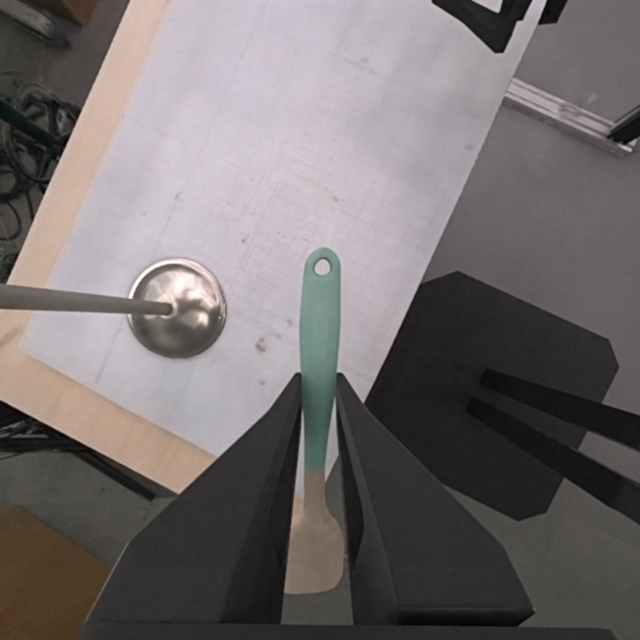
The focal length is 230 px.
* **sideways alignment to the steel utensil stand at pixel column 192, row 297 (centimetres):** 18.2 left
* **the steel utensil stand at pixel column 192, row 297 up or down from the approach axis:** down
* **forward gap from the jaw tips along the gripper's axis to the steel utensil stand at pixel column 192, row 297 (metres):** 0.213
